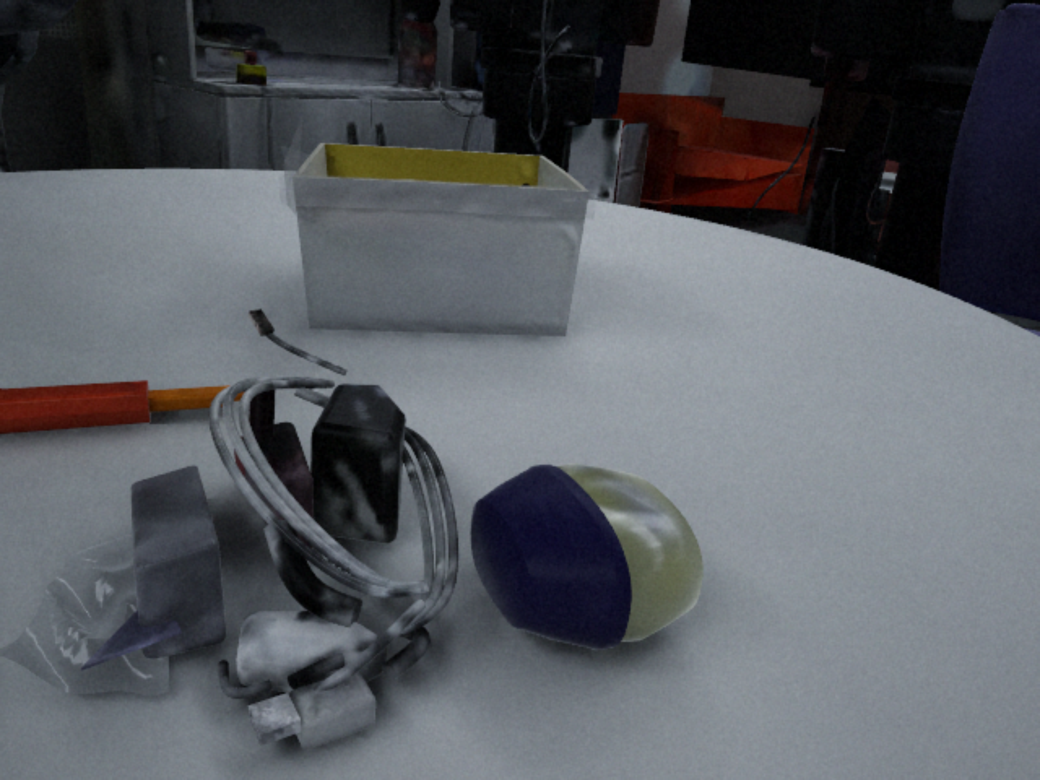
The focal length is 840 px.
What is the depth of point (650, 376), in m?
0.53
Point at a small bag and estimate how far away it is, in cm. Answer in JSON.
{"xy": [142, 619], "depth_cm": 25.7}
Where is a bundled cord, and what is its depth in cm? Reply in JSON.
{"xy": [355, 473], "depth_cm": 32.1}
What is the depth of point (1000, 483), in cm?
42.5
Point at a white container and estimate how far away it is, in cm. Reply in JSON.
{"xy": [374, 254], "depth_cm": 54.8}
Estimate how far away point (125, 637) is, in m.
0.25
